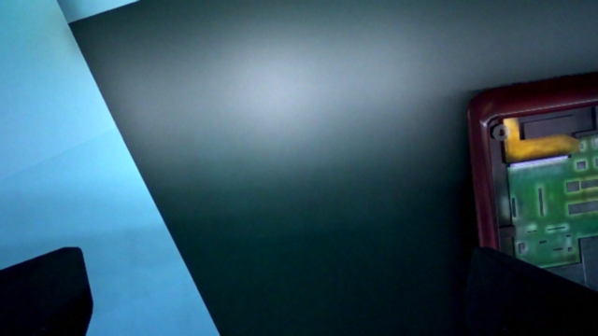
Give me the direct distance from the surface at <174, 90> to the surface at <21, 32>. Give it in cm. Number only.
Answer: 4.3
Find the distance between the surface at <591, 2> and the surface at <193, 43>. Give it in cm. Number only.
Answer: 11.3
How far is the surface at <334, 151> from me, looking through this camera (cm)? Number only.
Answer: 15.0
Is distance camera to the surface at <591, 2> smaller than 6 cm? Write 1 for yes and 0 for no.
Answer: 0
